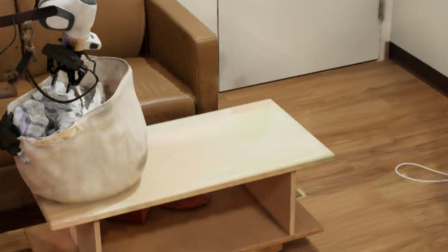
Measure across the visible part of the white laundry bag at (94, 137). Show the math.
Actual size ≈ 46.1 cm
Endpoints: (44, 197), (135, 91)
Size in pixels = sqrt((135 - 44)^2 + (197 - 91)^2) = 140 px
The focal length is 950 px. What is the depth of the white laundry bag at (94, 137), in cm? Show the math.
Distance from the camera = focal length * actual size / size in pixels = 950 * 46.1 / 140 = 312.8 cm
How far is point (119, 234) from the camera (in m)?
3.55
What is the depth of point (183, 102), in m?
3.87
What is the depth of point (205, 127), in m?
3.62
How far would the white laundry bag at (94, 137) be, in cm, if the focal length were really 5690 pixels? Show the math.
Distance from the camera = focal length * actual size / size in pixels = 5690 * 46.1 / 140 = 1873.6 cm
